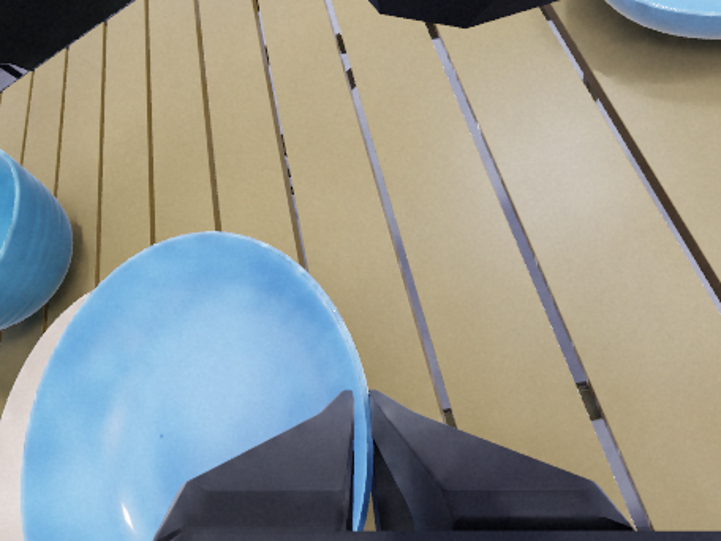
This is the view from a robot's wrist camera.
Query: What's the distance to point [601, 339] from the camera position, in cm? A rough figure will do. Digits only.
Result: 17
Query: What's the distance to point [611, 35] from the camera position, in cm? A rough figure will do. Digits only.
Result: 20
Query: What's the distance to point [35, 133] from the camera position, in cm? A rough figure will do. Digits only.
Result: 38
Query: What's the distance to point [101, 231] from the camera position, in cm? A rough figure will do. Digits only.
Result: 30
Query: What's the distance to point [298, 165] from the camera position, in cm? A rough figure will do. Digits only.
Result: 25
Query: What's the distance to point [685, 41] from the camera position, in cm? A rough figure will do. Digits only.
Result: 19
